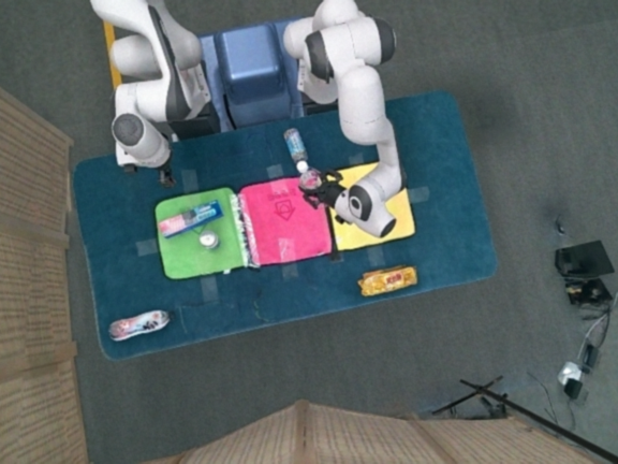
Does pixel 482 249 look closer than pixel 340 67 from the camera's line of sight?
No

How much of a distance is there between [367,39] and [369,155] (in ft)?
2.20

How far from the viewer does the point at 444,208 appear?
1742 mm

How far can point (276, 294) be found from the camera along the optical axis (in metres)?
1.69

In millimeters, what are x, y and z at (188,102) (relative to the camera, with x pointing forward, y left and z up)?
(1181, 284, 305)

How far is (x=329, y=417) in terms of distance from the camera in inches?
80.83

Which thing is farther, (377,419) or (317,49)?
(377,419)

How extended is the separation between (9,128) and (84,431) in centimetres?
135.1

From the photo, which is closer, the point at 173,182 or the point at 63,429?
the point at 173,182

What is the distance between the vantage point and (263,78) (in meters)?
1.81

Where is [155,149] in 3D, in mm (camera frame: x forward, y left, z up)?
(1188, 364, 194)

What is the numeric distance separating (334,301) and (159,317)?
22.66 inches

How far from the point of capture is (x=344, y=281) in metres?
1.70

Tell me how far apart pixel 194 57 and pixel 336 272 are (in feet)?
2.66

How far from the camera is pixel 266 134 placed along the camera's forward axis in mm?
1780

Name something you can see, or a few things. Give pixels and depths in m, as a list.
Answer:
- yellow biscuit package [381,285]: 1.631 m
- pink mat [289,223]: 1.728 m

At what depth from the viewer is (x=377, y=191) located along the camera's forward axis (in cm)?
133.4

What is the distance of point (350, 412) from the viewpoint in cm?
223.4
